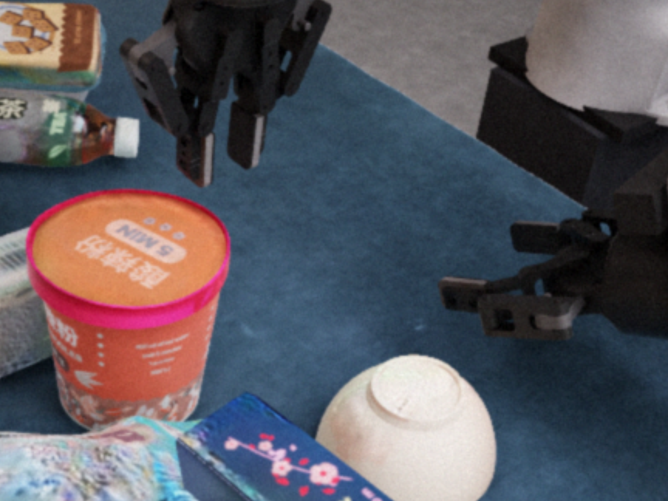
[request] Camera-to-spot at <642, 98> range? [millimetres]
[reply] 1160 mm
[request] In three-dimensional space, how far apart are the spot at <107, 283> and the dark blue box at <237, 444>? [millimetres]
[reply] 178 mm
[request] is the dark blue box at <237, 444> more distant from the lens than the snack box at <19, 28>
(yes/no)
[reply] no
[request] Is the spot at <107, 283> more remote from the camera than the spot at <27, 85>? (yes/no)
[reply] no
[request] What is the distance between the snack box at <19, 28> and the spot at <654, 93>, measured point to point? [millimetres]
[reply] 555 mm
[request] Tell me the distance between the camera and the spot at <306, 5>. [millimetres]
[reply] 740 mm
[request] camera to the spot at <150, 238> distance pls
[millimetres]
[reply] 762 mm
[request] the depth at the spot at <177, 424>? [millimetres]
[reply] 785 mm
